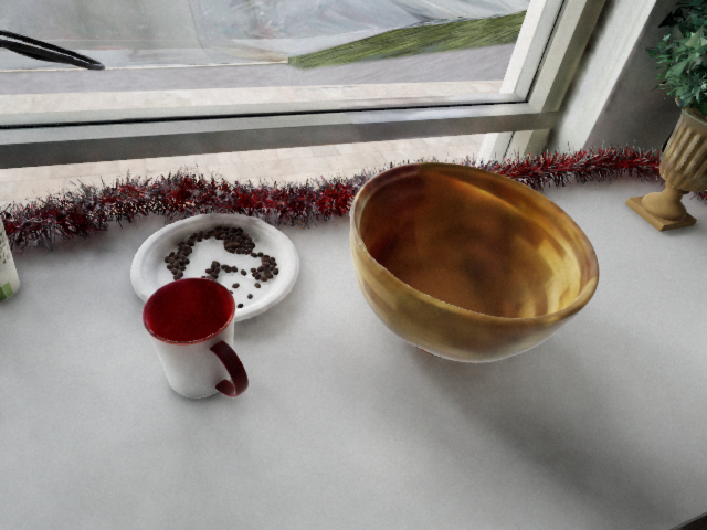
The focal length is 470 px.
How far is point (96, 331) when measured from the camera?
0.564 m

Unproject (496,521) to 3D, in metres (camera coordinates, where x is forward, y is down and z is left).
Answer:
(0.458, 0.252, -0.141)

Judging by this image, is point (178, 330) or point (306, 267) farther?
point (306, 267)

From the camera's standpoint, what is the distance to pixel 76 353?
0.539 meters

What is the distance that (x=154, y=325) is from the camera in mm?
480

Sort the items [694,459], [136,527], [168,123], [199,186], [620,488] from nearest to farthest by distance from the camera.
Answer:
1. [136,527]
2. [620,488]
3. [694,459]
4. [199,186]
5. [168,123]

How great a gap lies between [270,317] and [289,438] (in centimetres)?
17.0

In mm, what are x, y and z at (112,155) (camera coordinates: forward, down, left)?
(799, -188, 414)

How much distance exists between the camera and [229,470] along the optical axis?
0.463 meters

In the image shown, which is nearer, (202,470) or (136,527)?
(136,527)

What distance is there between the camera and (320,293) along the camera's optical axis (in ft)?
2.147

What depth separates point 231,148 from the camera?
0.867 metres

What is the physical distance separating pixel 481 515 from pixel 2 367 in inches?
21.04

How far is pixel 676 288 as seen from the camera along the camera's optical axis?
2.472 feet

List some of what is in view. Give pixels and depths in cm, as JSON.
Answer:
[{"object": "red silver tinsel garland", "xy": [50, 218], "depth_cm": 65.7}, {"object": "white plate", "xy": [276, 268], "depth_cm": 66.8}, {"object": "wooden bowl", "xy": [455, 298], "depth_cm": 66.2}]

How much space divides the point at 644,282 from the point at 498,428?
1.351ft

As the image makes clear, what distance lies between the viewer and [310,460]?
0.480 m

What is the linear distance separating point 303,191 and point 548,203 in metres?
0.363
